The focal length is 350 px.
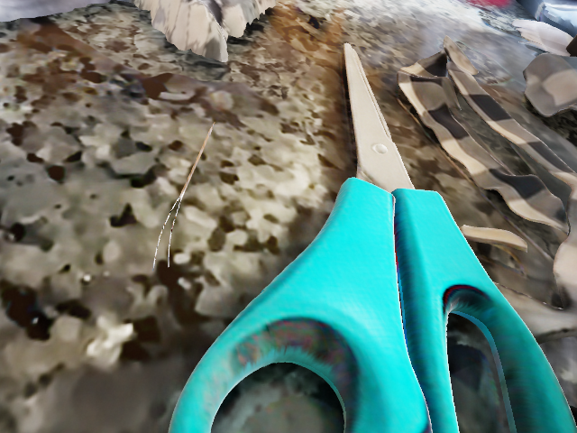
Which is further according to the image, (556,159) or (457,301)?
(556,159)

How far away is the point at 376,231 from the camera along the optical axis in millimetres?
85

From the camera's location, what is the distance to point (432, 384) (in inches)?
2.58

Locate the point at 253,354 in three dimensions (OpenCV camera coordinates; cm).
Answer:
(-0.6, 2.5, 6.2)

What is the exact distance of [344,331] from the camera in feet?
0.22

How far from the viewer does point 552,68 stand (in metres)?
0.18

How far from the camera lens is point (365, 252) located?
8.0 cm

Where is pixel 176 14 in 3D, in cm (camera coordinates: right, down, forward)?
(-4.5, -8.1, 14.1)

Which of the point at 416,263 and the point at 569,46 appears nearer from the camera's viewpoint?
the point at 416,263

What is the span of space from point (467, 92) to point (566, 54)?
4.55 inches

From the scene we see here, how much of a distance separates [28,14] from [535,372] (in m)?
0.20

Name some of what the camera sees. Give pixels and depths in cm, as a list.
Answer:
- teal handled scissors (375, 239): 8.3 cm
- beige snippet (475, 234): 10.9 cm
- long checkered fabric strip (429, 96): 15.2 cm

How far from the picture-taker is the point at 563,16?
0.826 ft

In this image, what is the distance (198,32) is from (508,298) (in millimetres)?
141

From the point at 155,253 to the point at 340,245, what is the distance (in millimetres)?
45

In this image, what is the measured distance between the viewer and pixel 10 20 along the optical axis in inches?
5.16

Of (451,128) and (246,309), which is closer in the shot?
(246,309)

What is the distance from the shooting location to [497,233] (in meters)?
0.11
